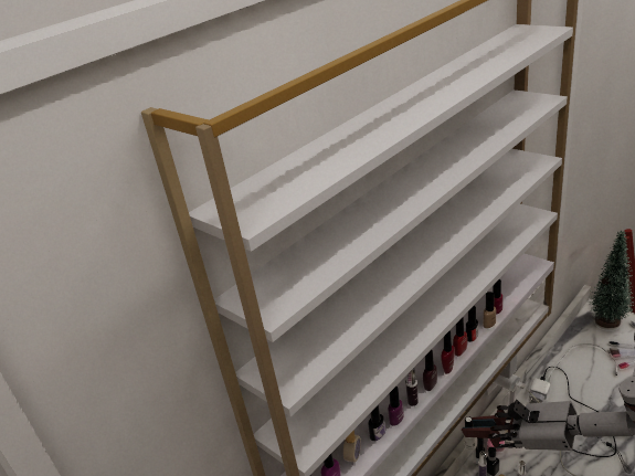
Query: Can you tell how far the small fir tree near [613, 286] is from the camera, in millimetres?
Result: 1839 millimeters.
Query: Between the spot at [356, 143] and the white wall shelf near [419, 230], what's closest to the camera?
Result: The spot at [356, 143].
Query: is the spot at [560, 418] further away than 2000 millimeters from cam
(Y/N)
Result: N.
